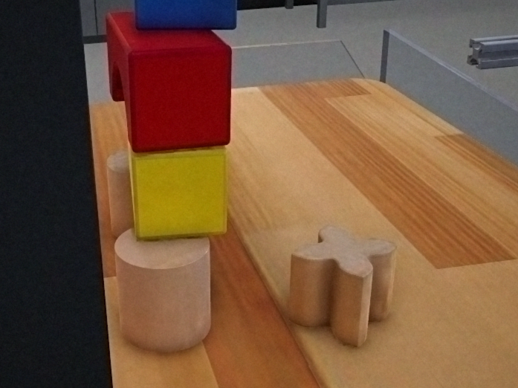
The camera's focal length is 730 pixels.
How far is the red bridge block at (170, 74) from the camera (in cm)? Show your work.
Physical size ≈ 3.6 cm
Edges: (168, 30), (175, 149)
Size in pixels = sqrt((175 - 168)^2 + (149 - 30)^2) = 119 px
Depth = focal length * physical size / size in pixels = 730 * 3.6 / 119 = 22.1 cm
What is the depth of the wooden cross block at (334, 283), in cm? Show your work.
Physical size ≈ 3.4 cm
Edges: (290, 271), (391, 299)
Size in pixels = sqrt((391 - 290)^2 + (299 - 271)^2) = 105 px
Depth = focal length * physical size / size in pixels = 730 * 3.4 / 105 = 23.6 cm
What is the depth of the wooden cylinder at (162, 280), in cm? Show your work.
Physical size ≈ 3.4 cm
Edges: (162, 238), (162, 352)
Size in pixels = 352 - 238 = 114 px
Depth = focal length * physical size / size in pixels = 730 * 3.4 / 114 = 21.8 cm
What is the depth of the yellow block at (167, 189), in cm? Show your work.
Physical size ≈ 2.9 cm
Edges: (131, 189), (227, 189)
Size in pixels = 227 - 131 = 96 px
Depth = focal length * physical size / size in pixels = 730 * 2.9 / 96 = 22.1 cm
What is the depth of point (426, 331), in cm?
22.4
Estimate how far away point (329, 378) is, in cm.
20.6
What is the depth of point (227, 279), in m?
0.256
